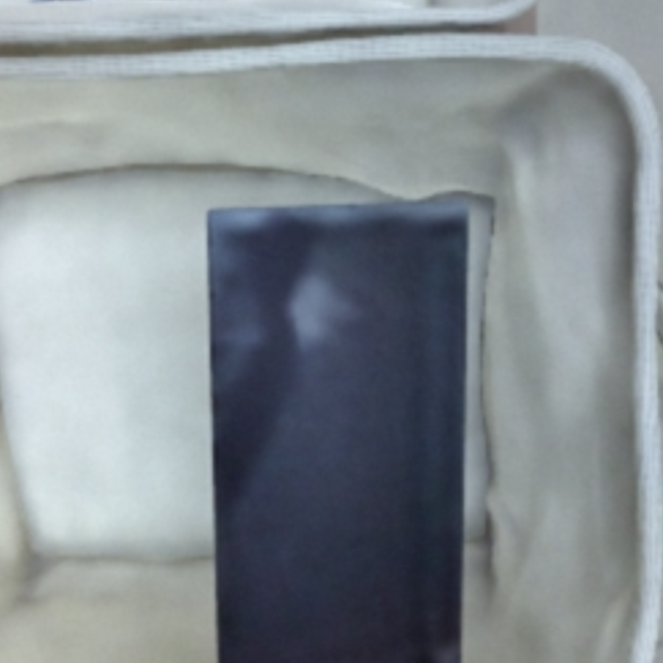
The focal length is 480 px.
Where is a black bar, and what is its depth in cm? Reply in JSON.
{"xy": [369, 432], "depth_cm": 10.2}
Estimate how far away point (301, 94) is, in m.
0.158
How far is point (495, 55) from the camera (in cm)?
13.5
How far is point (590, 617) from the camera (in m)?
0.179
